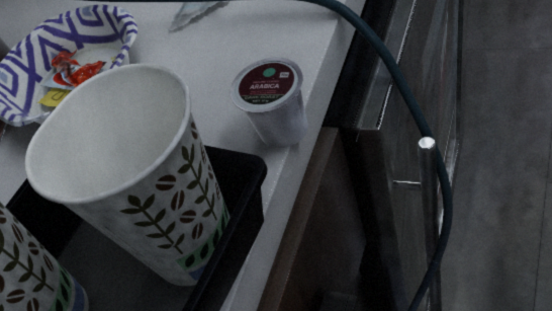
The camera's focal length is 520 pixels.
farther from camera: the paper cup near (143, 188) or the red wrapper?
the red wrapper
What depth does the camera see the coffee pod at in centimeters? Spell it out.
thirty-four centimetres
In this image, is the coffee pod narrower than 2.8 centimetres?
no
